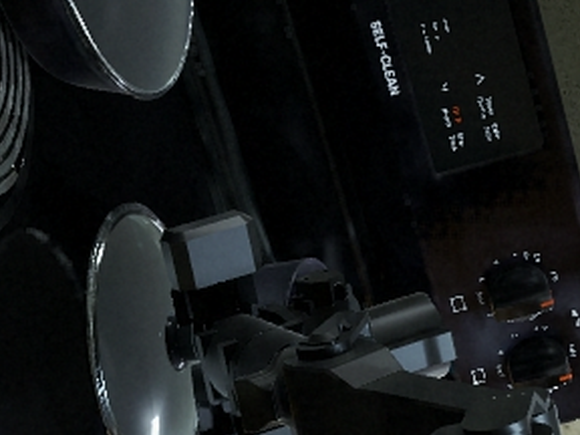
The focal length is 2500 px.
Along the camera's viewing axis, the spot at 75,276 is 1.77 metres out.
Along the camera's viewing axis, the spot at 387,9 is 1.98 metres out.
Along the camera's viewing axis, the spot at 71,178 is 1.79 metres out.
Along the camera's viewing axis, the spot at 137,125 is 1.93 metres out.
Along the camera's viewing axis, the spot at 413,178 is 2.04 metres out.
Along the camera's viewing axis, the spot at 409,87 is 2.01 metres out.
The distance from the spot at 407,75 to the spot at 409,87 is 0.01 metres.
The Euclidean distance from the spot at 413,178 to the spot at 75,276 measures 0.38 metres.
